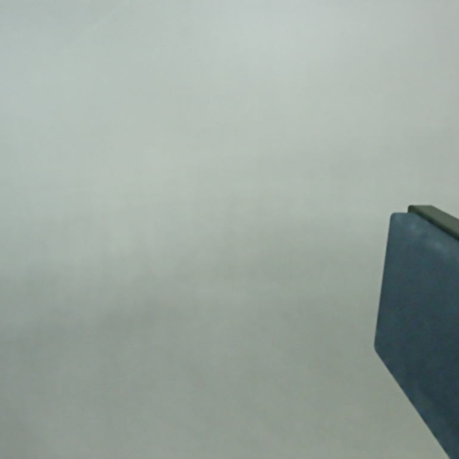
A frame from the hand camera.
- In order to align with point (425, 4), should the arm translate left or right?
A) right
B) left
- A) right
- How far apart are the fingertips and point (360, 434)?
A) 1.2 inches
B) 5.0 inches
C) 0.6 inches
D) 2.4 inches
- B) 5.0 inches
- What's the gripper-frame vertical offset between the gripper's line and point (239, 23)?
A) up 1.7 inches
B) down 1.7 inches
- A) up 1.7 inches
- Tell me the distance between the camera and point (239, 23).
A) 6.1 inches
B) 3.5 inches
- A) 6.1 inches
